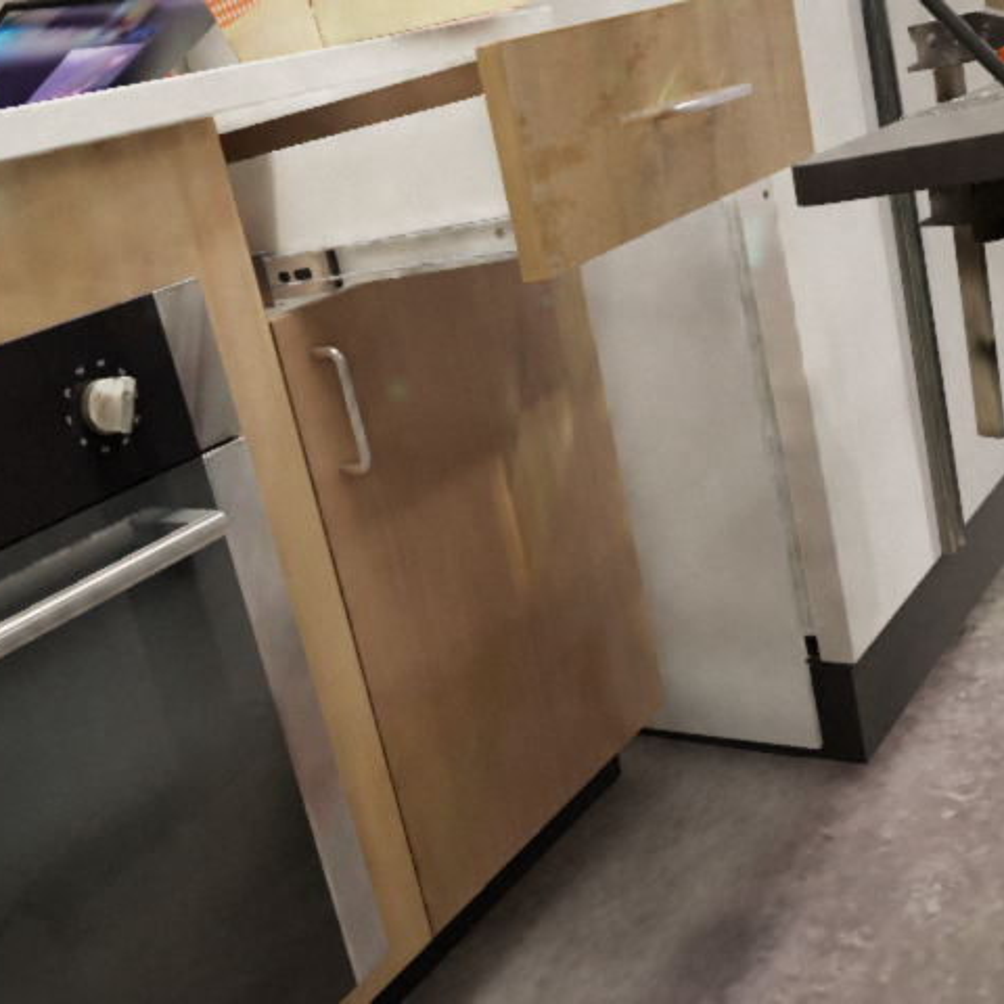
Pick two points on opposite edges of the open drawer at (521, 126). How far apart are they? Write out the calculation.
True size ≈ 15.2 cm
Edges: (498, 39), (560, 273)
Size in the image = √((560 − 498)² + (273 − 39)²) = 242 px
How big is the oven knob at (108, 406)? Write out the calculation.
True size ≈ 3.7 cm
Edges: (108, 379), (108, 434)
Size in the image = 434 − 379 = 55 px
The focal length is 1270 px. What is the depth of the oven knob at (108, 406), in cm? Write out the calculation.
Depth = focal length × true size / size in the image = 1270 × 3.7 / 55 = 85.4 cm
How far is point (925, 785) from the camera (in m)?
1.375
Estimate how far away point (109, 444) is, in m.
0.858
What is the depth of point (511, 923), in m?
1.328
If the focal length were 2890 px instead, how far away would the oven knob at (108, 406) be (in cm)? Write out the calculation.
Depth = focal length × true size / size in the image = 2890 × 3.7 / 55 = 194.4 cm
